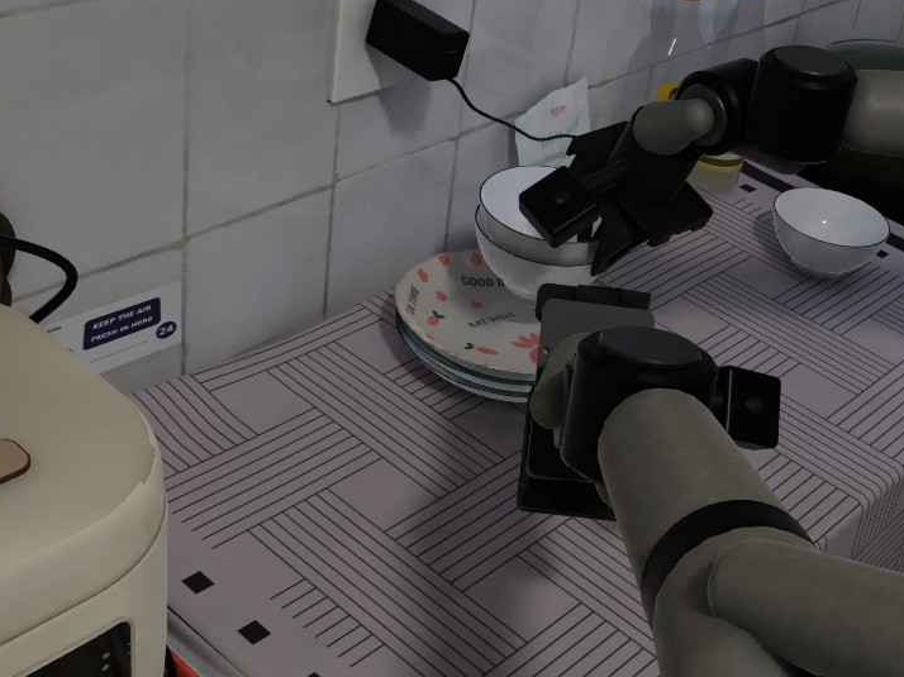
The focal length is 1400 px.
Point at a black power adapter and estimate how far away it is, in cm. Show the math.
Position in the image: (427, 29)
Edge pixels: (372, 12), (460, 63)
Size in pixels = √((460 − 372)² + (63 − 12)²) = 102 px
Actual size ≈ 7.7 cm
Distance from the camera = focal length × actual size ÷ size in pixels = 1400 × 7.7 ÷ 102 = 105.7 cm
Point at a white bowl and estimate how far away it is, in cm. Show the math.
Position in the image: (817, 248)
Edge pixels: (776, 232), (889, 232)
Size in pixels = 889 − 776 = 113 px
Actual size ≈ 11.2 cm
Distance from the camera = focal length × actual size ÷ size in pixels = 1400 × 11.2 ÷ 113 = 138.8 cm
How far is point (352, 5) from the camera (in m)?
1.044
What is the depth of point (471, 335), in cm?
114.3
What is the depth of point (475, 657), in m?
0.890
